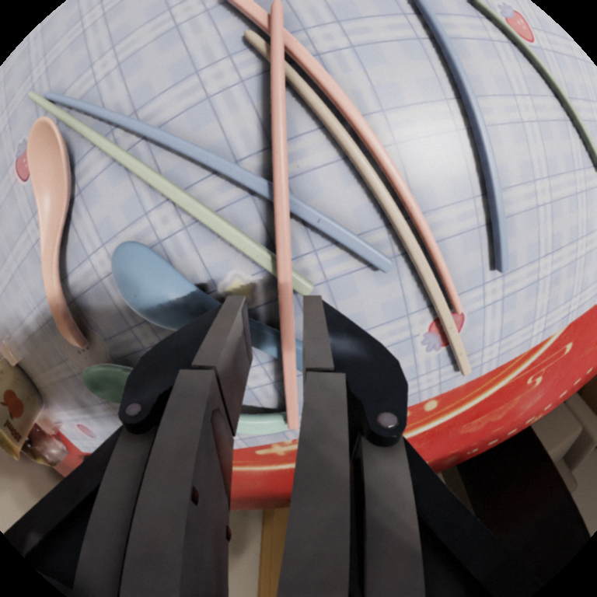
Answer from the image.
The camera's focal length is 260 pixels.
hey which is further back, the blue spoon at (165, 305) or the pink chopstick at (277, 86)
the blue spoon
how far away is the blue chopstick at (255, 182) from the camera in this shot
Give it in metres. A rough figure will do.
0.10 m
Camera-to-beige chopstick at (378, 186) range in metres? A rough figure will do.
0.10 m
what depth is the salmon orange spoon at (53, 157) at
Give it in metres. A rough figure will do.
0.08 m
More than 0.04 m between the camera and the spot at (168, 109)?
yes
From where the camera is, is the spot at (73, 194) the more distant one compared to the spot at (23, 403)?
no
